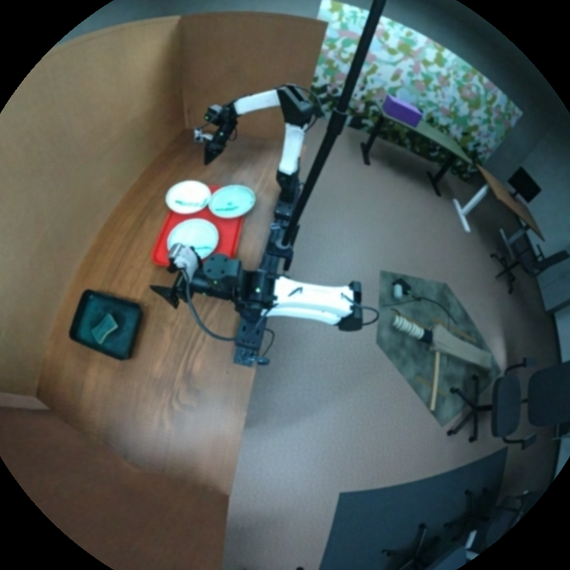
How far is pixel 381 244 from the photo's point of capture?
1.93 m

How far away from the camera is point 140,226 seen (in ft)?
2.51

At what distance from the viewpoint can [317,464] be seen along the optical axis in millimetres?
1101

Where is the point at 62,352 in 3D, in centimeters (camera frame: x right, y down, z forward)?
(-77.3, 23.6, 50.4)

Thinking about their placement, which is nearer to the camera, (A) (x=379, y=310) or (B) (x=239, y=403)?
(B) (x=239, y=403)

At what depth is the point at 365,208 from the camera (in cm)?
210.6

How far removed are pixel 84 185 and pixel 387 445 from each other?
215.0cm

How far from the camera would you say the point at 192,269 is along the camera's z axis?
1.555ft

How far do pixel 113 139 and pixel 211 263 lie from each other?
2.593 feet

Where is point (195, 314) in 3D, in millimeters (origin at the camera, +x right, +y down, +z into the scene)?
(-140, 46, 339)

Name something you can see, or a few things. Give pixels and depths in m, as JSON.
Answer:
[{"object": "dark tray", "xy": [121, 349], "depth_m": 0.562}, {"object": "sponge", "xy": [110, 323], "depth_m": 0.570}, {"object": "plate", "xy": [237, 197], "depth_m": 0.877}]

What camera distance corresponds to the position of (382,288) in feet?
5.66

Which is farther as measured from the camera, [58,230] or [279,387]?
[279,387]

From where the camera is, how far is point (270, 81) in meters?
0.83

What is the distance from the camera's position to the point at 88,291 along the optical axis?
0.58 m

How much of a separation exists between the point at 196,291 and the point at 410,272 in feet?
6.26

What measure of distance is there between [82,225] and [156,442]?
2.634 ft

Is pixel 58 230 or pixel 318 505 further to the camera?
pixel 318 505
